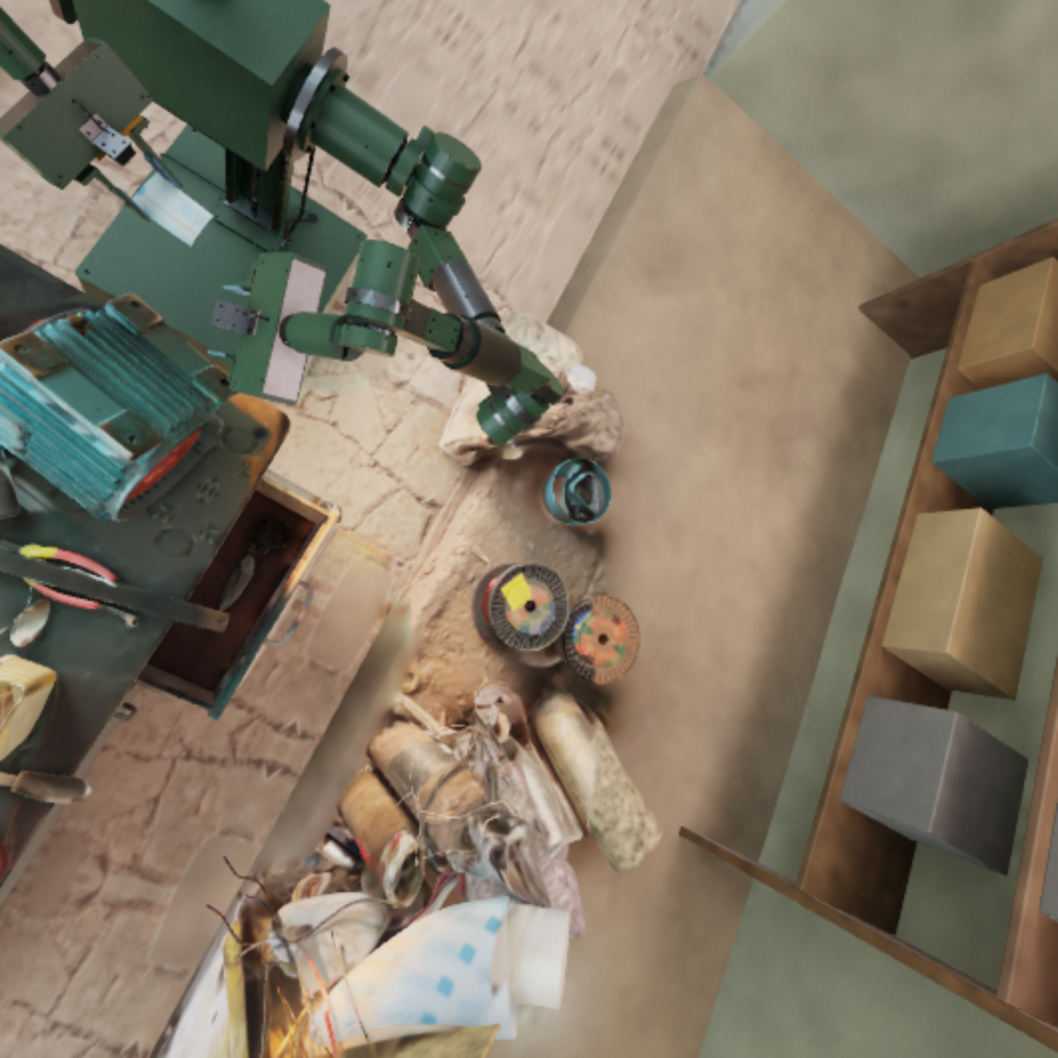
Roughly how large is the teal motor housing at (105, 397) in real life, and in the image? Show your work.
Physical span ≈ 27.2 cm
Edge pixels: (20, 332), (193, 465)
Apparent span = √((193 − 20)² + (465 − 332)²) = 218 px
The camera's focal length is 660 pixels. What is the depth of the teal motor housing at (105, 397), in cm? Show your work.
Depth = focal length × physical span ÷ apparent span = 660 × 27.2 ÷ 218 = 82.3 cm
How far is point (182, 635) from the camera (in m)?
1.112
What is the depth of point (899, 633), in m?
1.894
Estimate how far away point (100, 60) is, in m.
0.729
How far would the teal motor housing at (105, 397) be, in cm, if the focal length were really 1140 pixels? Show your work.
Depth = focal length × physical span ÷ apparent span = 1140 × 27.2 ÷ 218 = 142.2 cm
